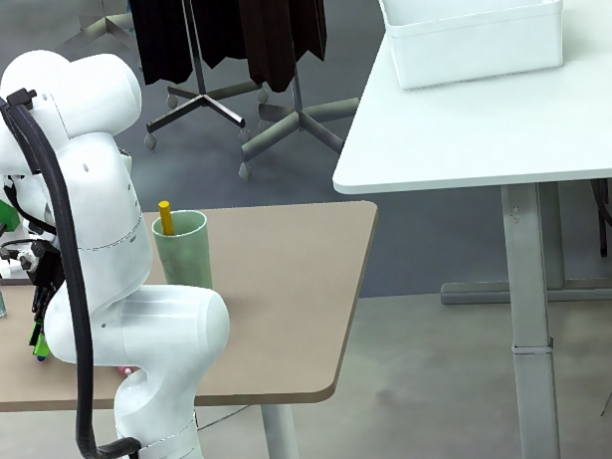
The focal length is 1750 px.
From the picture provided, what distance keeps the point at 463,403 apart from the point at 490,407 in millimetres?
66

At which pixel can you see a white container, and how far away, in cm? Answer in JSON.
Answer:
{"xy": [487, 34], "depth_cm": 347.5}

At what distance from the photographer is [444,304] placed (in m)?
4.51

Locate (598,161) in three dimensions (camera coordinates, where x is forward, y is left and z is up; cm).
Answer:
(313.6, -51.9, 12.0)

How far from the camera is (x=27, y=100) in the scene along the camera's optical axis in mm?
2152

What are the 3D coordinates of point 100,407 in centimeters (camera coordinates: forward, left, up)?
(266.7, 31.4, -27.2)

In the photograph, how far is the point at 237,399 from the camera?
262.4 centimetres

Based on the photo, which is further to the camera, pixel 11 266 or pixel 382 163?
pixel 382 163

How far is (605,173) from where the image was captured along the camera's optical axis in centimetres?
311.6

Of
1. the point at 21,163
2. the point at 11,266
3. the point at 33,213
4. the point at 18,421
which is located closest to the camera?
the point at 21,163

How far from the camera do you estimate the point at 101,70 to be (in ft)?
7.24

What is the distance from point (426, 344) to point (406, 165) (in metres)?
1.21

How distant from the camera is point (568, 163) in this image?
10.317 ft

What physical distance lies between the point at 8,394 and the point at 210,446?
142.8 centimetres

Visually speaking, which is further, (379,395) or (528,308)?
(379,395)

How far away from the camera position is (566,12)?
3.78m

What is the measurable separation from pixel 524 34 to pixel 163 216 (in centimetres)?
105.8

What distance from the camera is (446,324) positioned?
14.554 feet
